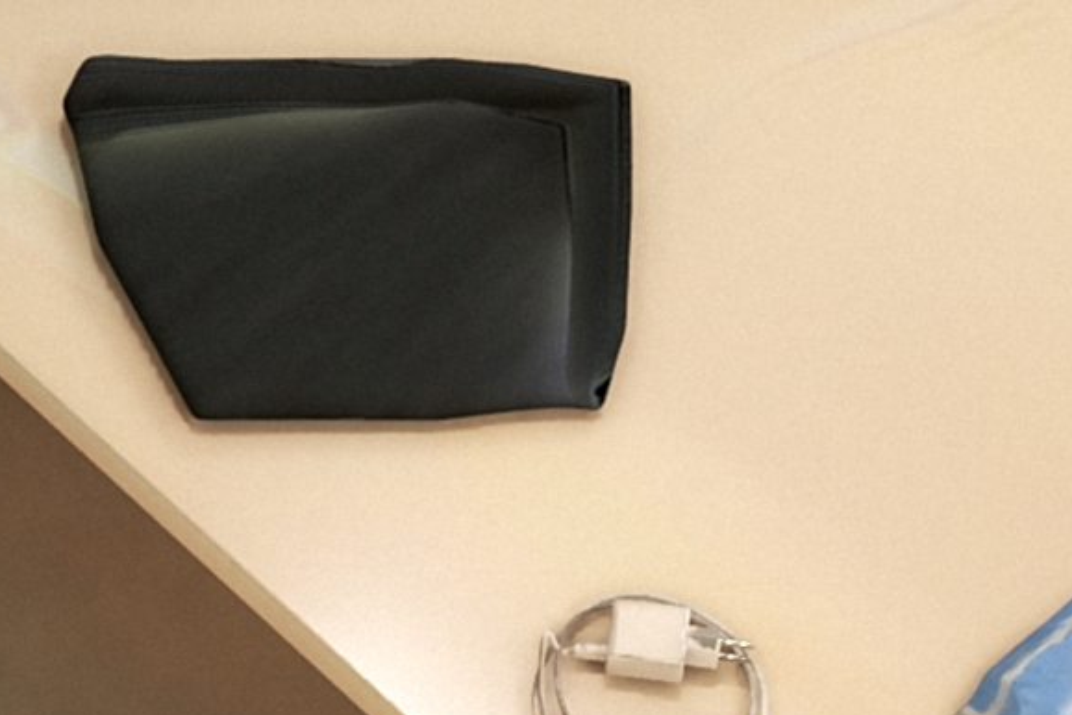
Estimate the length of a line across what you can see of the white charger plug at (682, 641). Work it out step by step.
True size ≈ 3.8 cm
Opposite edges: (678, 681), (686, 607)
Size in pixels = √((686 − 678)² + (681 − 607)²) = 74 px
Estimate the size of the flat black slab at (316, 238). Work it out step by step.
True size ≈ 28.4 cm
Opposite edges: (96, 236), (631, 242)
Size in pixels = √((631 − 96)² + (242 − 236)²) = 535 px
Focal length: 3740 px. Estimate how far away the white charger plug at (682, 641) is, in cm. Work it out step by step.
Depth = focal length × true size ÷ size in pixels = 3740 × 3.8 ÷ 74 = 192.1 cm
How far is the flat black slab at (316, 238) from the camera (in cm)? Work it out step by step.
Depth = focal length × true size ÷ size in pixels = 3740 × 28.4 ÷ 535 = 198.5 cm
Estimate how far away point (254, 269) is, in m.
1.968
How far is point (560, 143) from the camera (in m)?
2.016
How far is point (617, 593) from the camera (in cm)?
194.0
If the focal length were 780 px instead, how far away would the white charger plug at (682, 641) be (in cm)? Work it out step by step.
Depth = focal length × true size ÷ size in pixels = 780 × 3.8 ÷ 74 = 40.1 cm
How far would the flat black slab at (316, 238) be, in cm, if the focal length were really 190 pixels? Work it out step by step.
Depth = focal length × true size ÷ size in pixels = 190 × 28.4 ÷ 535 = 10.1 cm
